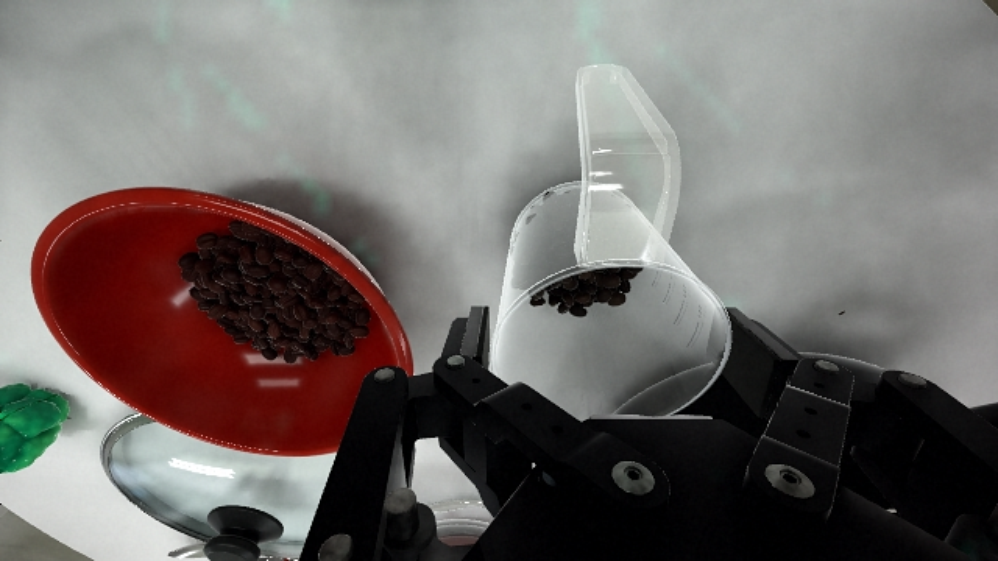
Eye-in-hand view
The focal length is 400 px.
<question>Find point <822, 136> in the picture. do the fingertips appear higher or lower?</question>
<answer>Lower.</answer>
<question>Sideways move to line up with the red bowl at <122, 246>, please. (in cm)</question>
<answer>21.1 centimeters to the left.</answer>
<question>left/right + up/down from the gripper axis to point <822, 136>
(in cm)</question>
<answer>10.2 centimeters to the right, 7.1 centimeters up.</answer>
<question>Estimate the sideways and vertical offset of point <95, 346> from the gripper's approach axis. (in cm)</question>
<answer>23.6 centimeters to the left, 2.4 centimeters down.</answer>
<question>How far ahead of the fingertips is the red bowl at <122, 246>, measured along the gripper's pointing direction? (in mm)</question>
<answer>15 millimeters.</answer>
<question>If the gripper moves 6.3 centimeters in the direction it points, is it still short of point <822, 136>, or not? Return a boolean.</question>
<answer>False</answer>
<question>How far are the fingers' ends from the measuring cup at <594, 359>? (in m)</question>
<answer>0.027 meters.</answer>
